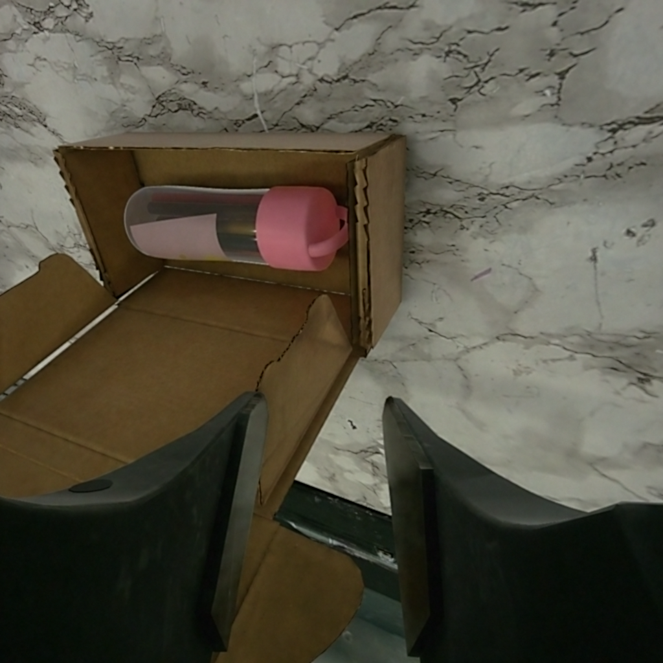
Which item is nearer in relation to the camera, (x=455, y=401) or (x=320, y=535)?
(x=455, y=401)

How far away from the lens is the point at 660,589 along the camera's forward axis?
1.12 inches

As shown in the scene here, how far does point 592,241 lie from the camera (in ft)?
0.65

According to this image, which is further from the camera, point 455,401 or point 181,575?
point 455,401

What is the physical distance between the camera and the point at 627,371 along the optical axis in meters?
0.22

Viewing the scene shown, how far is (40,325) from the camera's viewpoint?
0.24m

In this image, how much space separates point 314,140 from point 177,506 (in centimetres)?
17.1

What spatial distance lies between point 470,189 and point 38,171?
0.32 meters

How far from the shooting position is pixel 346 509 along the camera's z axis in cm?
38.9

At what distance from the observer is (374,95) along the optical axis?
0.20 m

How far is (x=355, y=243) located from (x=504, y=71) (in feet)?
0.30

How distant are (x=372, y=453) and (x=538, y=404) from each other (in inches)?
5.21

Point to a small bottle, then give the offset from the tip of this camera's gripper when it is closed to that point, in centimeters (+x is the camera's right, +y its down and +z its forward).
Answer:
[166,208], offset (-9.0, -8.8, 10.5)

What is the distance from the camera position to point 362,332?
214 millimetres

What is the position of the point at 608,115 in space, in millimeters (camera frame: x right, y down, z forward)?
(109, -85, 173)

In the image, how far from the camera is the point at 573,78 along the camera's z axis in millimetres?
172

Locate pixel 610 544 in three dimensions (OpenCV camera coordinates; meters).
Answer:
(0.021, 0.016, 0.032)

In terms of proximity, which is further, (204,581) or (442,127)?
(442,127)
